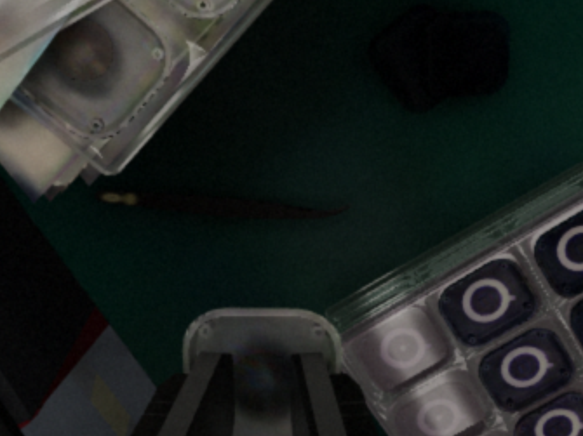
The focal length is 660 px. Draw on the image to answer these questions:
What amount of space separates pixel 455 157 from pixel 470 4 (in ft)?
0.257

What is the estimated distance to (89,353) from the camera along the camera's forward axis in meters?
1.193

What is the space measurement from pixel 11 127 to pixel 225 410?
95 millimetres

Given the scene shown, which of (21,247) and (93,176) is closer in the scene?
(93,176)

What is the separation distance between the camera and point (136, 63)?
17.1 cm

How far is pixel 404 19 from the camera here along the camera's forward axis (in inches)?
12.56

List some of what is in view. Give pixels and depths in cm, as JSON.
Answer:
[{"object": "black tweezers", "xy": [181, 202], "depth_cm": 34.7}, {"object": "dark rounded-square case", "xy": [526, 372], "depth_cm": 34.1}]

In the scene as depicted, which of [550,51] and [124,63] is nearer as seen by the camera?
[124,63]

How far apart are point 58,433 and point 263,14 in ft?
3.688

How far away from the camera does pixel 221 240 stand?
14.13 inches

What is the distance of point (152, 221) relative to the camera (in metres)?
0.354

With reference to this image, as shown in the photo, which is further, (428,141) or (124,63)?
(428,141)

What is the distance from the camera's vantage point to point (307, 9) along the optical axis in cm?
32.1

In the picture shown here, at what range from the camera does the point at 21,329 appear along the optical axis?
419mm

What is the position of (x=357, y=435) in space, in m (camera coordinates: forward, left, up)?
(0.128, -0.013, -0.041)

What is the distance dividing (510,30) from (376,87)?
73 millimetres

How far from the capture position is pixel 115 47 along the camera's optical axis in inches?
6.69

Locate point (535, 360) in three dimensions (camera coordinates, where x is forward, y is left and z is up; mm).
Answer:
(338, -123, -72)
